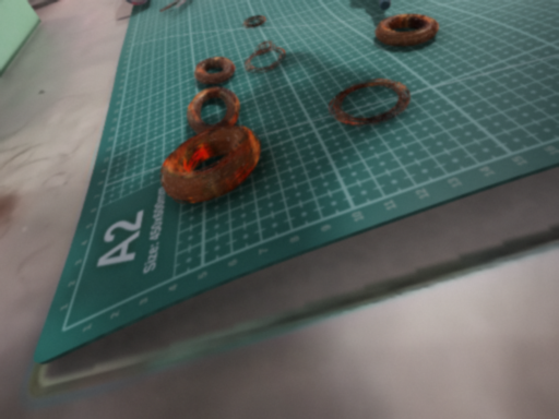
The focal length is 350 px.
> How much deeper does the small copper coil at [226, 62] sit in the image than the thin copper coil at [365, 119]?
Roughly 7.2 cm.
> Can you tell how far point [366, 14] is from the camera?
22.6 cm or so.
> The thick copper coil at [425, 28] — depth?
17.1 cm.
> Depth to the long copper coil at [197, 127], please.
Maybe 17.3 cm.
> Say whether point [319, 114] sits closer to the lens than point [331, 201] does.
Nope.
